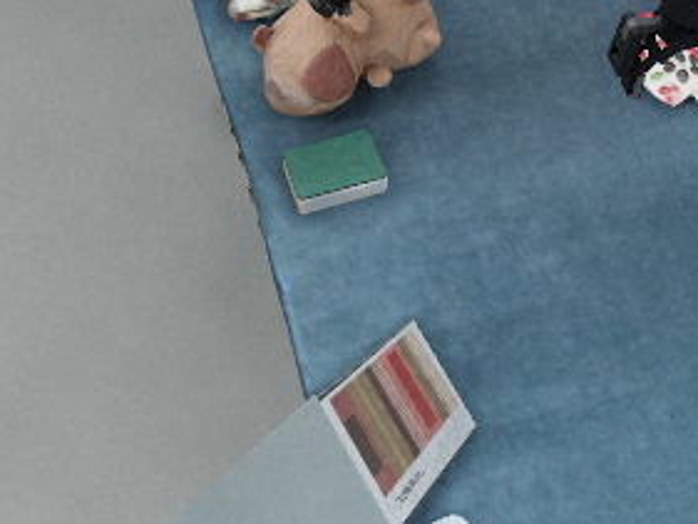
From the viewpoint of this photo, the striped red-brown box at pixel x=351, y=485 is 1.5 metres away.
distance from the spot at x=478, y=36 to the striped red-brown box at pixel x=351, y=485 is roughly 0.6 metres
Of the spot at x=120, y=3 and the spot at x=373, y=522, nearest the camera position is the spot at x=373, y=522.
